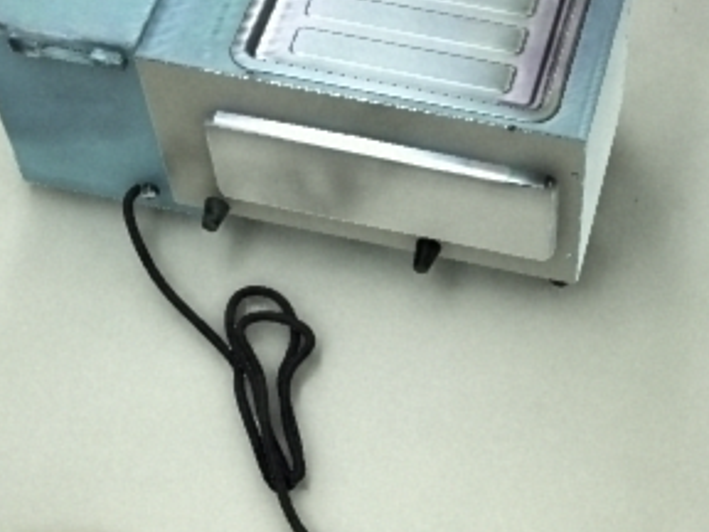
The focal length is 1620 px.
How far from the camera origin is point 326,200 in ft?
3.828

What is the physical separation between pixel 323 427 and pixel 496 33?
31.0cm

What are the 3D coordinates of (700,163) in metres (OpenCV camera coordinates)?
(0.276, -0.082, 1.278)

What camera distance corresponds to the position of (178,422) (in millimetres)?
1190

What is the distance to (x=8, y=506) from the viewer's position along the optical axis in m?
1.165

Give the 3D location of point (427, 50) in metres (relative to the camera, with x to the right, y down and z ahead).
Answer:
(0.050, -0.148, 1.107)

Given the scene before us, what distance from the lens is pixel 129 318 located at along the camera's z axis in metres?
1.241

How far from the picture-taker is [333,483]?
1.154 metres

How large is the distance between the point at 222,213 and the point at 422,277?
159mm

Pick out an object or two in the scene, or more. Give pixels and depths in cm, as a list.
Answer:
- grey tray (513,57): 110.0 cm
- light blue toaster oven (87,109): 118.8 cm

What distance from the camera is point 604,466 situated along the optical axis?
1144mm

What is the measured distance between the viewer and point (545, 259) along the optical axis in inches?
45.35

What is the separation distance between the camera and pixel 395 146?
43.68 inches
